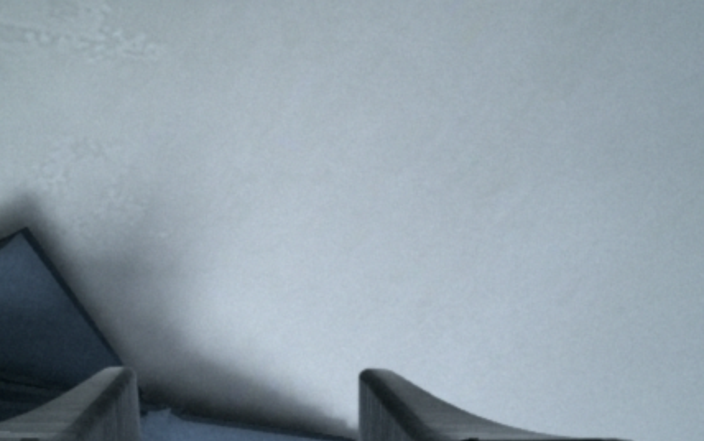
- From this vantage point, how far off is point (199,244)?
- around 28.2cm
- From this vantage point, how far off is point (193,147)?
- around 26.4cm
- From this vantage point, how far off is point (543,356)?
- around 35.9cm
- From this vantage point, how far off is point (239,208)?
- around 28.0cm
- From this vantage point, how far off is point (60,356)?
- around 27.6cm
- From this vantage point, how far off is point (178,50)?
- around 24.7cm
